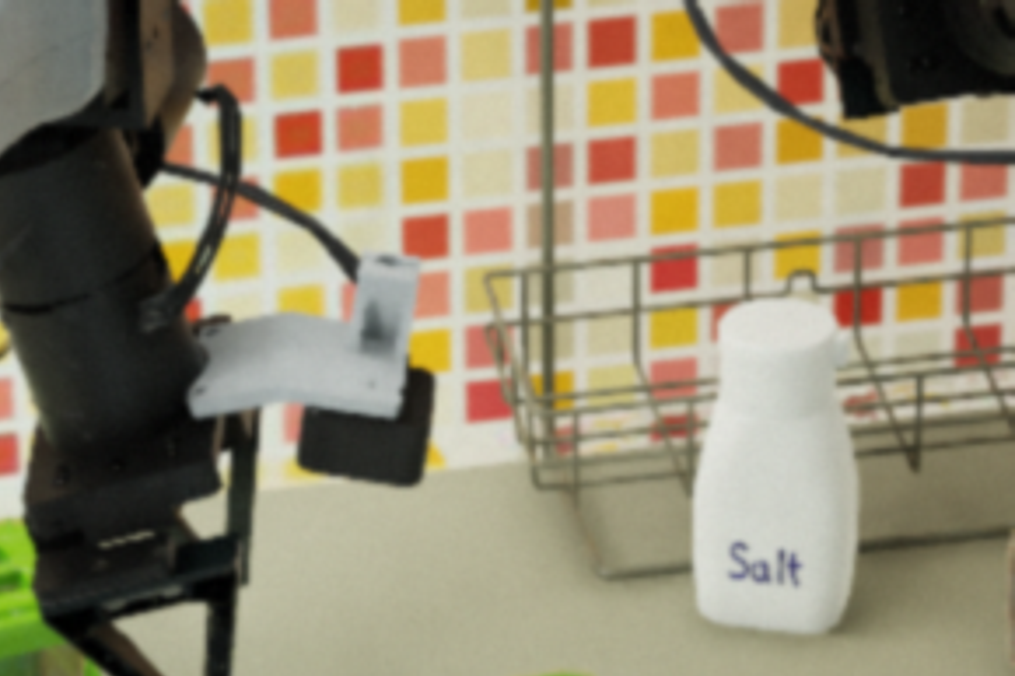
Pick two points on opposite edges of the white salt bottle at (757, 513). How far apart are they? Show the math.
Physical size ≈ 6.1 cm
Endpoints: (693, 513), (857, 513)
Size in the image = 857 - 693 = 164 px
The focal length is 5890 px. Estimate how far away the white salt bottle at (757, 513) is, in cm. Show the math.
Distance from the camera = focal length × physical size / size in the image = 5890 × 6.1 / 164 = 219.1 cm
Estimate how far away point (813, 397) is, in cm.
217.8
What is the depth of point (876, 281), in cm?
232.4
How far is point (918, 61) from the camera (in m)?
2.022
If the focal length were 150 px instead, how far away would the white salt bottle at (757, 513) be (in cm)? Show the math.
Distance from the camera = focal length × physical size / size in the image = 150 × 6.1 / 164 = 5.6 cm
